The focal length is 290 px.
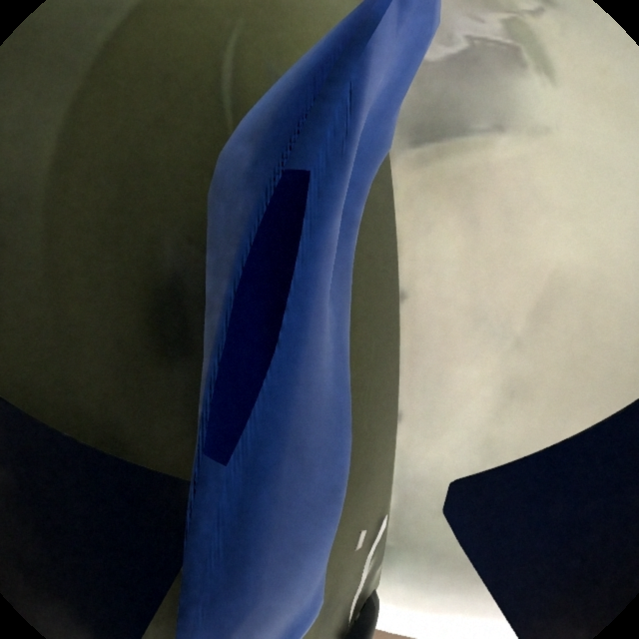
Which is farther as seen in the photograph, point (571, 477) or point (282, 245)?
point (282, 245)

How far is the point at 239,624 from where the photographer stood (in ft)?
0.078

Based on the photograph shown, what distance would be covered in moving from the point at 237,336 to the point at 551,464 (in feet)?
0.233

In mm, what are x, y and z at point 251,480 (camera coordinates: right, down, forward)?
(-5, 12, 19)

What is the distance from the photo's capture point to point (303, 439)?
32 millimetres

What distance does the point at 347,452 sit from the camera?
74 millimetres

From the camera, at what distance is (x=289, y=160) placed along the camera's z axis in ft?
0.051

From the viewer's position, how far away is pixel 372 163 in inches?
3.56

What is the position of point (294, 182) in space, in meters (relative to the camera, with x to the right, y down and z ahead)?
(-0.009, -0.048, 0.093)

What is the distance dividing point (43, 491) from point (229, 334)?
0.165 ft

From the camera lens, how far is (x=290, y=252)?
98 millimetres

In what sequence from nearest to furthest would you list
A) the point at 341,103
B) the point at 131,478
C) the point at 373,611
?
the point at 341,103, the point at 131,478, the point at 373,611

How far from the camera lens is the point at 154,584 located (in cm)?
3.3

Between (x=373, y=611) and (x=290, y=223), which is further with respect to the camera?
(x=373, y=611)

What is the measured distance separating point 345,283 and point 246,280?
0.033 m

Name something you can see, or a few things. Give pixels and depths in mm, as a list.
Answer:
- folded blue fabric (235,576): 20 mm

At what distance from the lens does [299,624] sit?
0.072 m

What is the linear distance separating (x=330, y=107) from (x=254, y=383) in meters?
0.069
